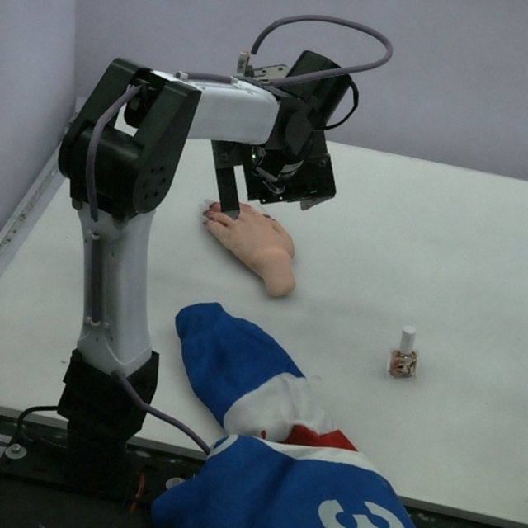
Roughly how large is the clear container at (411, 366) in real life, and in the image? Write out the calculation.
Real size ≈ 3.7 cm
Opposite edges: (387, 363), (419, 365)
Size in pixels = sqrt((419 - 387)^2 + (365 - 363)^2) = 32 px
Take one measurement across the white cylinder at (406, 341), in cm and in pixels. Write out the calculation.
Real size ≈ 3.3 cm
Opposite edges: (404, 353), (410, 325)
Size in pixels = sqrt((410 - 404)^2 + (353 - 325)^2) = 29 px
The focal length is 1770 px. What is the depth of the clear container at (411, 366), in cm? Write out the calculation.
Distance = focal length * real size / size in pixels = 1770 * 3.7 / 32 = 204.7 cm
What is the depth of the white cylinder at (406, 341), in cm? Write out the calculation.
Distance = focal length * real size / size in pixels = 1770 * 3.3 / 29 = 201.4 cm
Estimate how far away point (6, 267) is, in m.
2.201
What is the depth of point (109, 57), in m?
2.511
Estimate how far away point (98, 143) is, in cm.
163.3
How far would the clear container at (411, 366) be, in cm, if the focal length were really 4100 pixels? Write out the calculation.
Distance = focal length * real size / size in pixels = 4100 * 3.7 / 32 = 474.1 cm
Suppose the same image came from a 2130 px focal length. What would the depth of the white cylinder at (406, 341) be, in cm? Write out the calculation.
Distance = focal length * real size / size in pixels = 2130 * 3.3 / 29 = 242.4 cm
